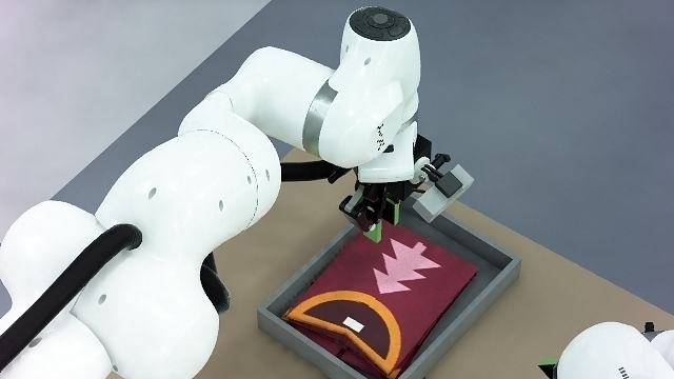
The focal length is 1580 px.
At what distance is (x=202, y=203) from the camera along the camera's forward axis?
1438 mm

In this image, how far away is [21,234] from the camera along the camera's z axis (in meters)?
1.44

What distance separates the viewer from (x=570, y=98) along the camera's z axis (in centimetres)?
350.7

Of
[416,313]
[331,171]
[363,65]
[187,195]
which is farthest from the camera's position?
[416,313]

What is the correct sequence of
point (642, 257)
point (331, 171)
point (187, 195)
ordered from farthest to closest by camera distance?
1. point (642, 257)
2. point (331, 171)
3. point (187, 195)

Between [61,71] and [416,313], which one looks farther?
[61,71]

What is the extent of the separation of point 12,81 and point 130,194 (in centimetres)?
218.5

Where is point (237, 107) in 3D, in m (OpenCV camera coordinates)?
(-0.105, -0.086, 1.670)

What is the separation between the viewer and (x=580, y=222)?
128.87 inches

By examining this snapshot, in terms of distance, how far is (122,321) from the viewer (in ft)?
4.60

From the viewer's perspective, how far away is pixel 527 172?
11.039 ft

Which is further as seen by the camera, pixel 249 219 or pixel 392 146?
pixel 392 146

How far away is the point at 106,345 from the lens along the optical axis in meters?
1.41

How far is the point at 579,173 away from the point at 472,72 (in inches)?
14.56

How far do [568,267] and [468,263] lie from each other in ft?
0.43

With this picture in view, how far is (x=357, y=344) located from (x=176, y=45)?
5.908 feet

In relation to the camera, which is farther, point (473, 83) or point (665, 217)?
point (473, 83)

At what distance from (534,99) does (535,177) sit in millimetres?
230

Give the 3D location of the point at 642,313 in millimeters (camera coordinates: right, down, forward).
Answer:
(387, 156, 2001)

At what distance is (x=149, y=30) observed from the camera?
11.982 feet

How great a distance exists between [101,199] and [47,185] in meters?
0.12

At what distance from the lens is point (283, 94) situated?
1718 mm

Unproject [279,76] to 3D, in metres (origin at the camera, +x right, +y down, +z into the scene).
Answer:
(-0.062, -0.123, 1.725)
